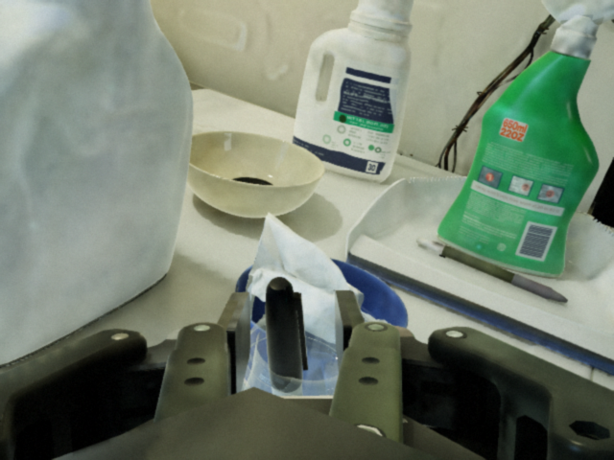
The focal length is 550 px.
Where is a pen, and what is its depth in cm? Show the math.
Pixel: (463, 259)
Edges: (416, 239), (567, 301)
Span in the image = sqrt((567 - 416)^2 + (301 - 239)^2) = 163 px
Real span ≈ 14.2 cm
Depth = focal length * real span / span in the image = 550 * 14.2 / 163 = 47.9 cm
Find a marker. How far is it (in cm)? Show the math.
Pixel: (292, 352)
Edges: (265, 330), (303, 326)
Span in the image = sqrt((303 - 265)^2 + (330 - 326)^2) = 38 px
Real span ≈ 1.3 cm
Depth = focal length * real span / span in the image = 550 * 1.3 / 38 = 18.8 cm
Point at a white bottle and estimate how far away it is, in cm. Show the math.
Pixel: (343, 74)
Edges: (337, 174), (366, 37)
Span in the image = sqrt((366 - 337)^2 + (174 - 37)^2) = 140 px
Real span ≈ 16.2 cm
Depth = focal length * real span / span in the image = 550 * 16.2 / 140 = 63.6 cm
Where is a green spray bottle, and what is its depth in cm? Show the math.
Pixel: (531, 141)
Edges: (478, 140), (592, 179)
Span in the image = sqrt((592 - 478)^2 + (179 - 140)^2) = 120 px
Real span ≈ 10.4 cm
Depth = focal length * real span / span in the image = 550 * 10.4 / 120 = 47.7 cm
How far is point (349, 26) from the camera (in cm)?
62.7
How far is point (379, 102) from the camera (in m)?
0.63
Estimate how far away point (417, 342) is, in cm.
13.9
